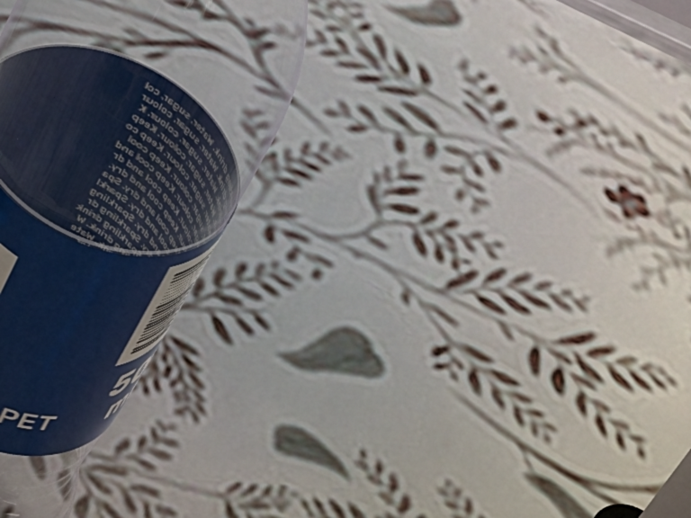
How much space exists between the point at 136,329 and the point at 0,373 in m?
0.032

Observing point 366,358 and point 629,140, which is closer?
point 366,358

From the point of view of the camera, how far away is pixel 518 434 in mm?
792

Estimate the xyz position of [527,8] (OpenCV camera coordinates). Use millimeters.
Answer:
(62, -85, 931)

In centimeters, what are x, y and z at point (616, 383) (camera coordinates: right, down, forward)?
(8.1, 3.7, 82.3)

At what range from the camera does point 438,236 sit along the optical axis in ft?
2.739

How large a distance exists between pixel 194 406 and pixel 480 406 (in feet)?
0.301

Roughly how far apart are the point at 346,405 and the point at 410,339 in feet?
0.125

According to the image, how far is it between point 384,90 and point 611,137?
0.082m

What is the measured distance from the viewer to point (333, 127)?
84.9 cm

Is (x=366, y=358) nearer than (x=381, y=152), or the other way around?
(x=366, y=358)

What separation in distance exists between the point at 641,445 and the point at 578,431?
0.068 ft

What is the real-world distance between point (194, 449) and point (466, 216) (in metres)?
0.148

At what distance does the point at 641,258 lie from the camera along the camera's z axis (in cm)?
86.7

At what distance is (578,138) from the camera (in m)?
0.895

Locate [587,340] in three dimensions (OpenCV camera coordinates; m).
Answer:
(0.073, 0.025, 0.831)

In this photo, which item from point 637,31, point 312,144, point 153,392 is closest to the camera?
point 153,392

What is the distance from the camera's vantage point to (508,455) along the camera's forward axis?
784 millimetres

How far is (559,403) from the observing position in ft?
2.649

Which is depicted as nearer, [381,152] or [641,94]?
[381,152]

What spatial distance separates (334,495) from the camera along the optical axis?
74.7cm

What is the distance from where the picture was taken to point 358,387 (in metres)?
0.778

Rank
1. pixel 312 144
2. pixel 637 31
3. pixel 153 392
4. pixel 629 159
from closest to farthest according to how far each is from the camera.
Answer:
1. pixel 153 392
2. pixel 312 144
3. pixel 629 159
4. pixel 637 31
